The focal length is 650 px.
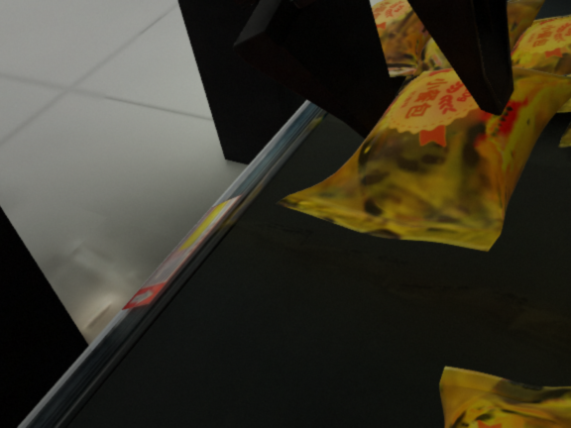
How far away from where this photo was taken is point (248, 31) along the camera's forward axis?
248 mm

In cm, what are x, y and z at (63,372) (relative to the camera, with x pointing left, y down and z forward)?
(24.1, 17.2, 70.9)

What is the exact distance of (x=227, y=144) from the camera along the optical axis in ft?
3.580

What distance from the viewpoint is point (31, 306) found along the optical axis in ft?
2.124

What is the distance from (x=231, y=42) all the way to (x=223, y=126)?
0.564ft

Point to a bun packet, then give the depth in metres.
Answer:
(448, 157), 0.219 metres

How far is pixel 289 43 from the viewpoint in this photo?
0.790ft

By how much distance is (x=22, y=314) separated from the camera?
2.100 ft

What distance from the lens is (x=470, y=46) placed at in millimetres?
204

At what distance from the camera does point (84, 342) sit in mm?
726

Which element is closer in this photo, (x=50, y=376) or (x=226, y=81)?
(x=50, y=376)

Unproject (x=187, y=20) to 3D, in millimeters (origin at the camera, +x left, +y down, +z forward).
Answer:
(141, -281, 944)

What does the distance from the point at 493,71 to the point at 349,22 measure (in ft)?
0.218

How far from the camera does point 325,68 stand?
0.822 feet

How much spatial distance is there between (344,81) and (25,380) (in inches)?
21.52

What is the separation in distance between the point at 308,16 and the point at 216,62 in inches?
29.44

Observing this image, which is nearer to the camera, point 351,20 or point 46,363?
point 351,20

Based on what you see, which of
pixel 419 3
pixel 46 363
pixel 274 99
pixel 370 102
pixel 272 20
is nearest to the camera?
pixel 419 3
